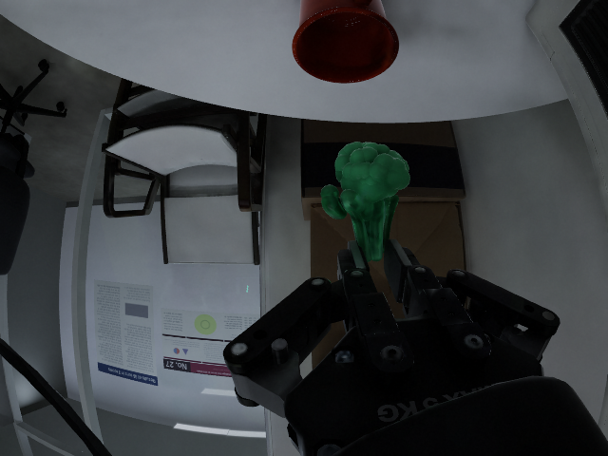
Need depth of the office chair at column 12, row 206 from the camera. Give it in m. Approximately 0.836 m
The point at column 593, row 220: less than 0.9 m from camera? Yes
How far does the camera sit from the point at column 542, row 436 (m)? Approximately 0.024 m
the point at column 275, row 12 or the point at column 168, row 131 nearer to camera The point at column 275, row 12
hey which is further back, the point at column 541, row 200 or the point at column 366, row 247 The point at column 541, row 200
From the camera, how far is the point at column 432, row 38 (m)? Approximately 0.262 m
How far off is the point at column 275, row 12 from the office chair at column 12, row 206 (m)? Approximately 1.460 m
